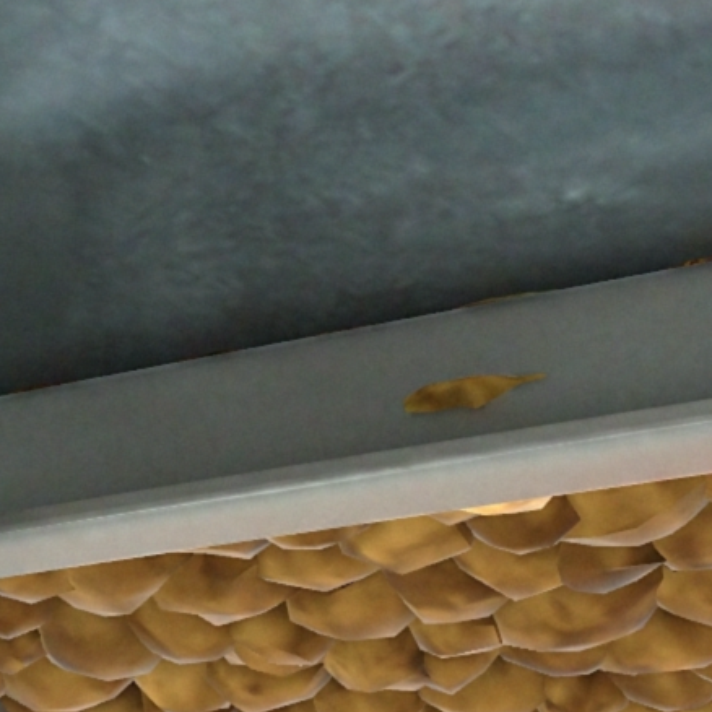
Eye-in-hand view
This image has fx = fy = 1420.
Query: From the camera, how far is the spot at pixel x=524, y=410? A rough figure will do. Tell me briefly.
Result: Roughly 19 cm from the viewpoint.
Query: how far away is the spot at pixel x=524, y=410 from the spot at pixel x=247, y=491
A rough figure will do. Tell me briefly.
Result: Around 4 cm, point to point.
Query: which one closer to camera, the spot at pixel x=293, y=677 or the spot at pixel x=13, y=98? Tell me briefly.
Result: The closer one is the spot at pixel x=13, y=98.
